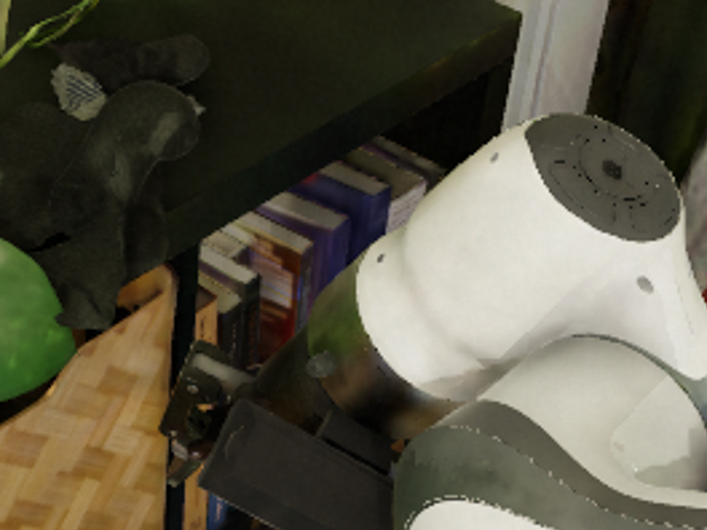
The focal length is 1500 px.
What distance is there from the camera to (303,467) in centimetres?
67.1

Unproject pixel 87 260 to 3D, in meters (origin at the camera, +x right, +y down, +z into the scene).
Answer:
(-0.152, -0.002, 0.855)

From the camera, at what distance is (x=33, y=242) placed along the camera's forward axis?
85.8cm

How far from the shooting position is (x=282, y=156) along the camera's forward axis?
38.81 inches

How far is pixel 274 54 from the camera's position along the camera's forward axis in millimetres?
1083

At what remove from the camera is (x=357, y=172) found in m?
1.183

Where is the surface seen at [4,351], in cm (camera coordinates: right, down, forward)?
(-18.5, 4.6, 79.4)

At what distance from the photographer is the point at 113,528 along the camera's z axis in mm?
990

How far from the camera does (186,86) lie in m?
1.032

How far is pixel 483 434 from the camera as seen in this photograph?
56.0 cm

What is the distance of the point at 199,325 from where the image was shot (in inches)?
41.48
